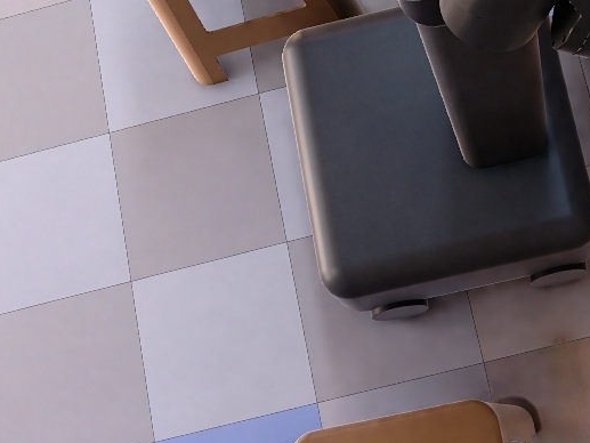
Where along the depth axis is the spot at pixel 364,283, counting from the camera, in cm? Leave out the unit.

177

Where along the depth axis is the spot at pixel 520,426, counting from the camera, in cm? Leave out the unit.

167

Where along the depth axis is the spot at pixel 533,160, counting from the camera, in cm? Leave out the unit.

173

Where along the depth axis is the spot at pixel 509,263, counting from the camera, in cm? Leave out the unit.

174

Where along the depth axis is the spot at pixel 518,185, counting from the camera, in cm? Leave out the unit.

173

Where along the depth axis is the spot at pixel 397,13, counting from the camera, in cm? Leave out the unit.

186

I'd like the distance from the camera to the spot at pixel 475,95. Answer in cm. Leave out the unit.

145

